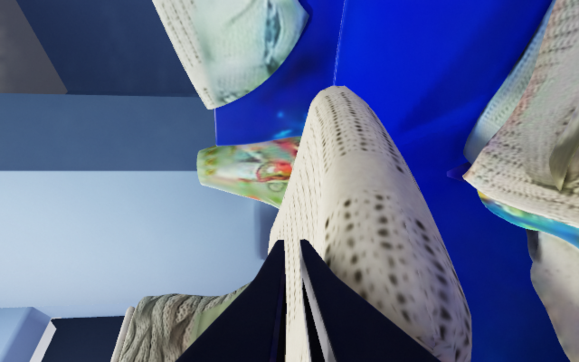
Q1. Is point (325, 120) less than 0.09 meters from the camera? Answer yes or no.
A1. No.

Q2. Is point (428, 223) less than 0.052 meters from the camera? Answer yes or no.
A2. No.

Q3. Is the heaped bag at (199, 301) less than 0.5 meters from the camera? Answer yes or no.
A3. No.

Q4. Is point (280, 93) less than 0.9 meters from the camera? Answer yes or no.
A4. Yes.

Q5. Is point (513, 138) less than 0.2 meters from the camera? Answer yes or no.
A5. No.

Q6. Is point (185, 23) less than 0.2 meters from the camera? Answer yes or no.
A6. No.

